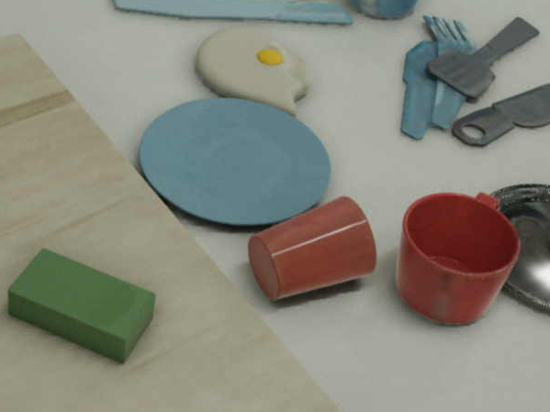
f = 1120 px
Input: please estimate depth for the gray spatula at pixel 466,68
Output: 27.8 inches.
Input: If I drew a straight line from the gray knife at pixel 534,106 to the gray spatula at pixel 466,68, how long would it be?
Output: 1.9 inches.
Input: Which is closest to the camera between the surface at 342,268 and the gray knife at pixel 534,106?
Output: The surface at 342,268.
Input: camera to the surface at 513,167 distance pls
Output: 25.6 inches.
Input: Give the depth of the red cup at pixel 283,256 relative to the camera.
Output: 20.6 inches.
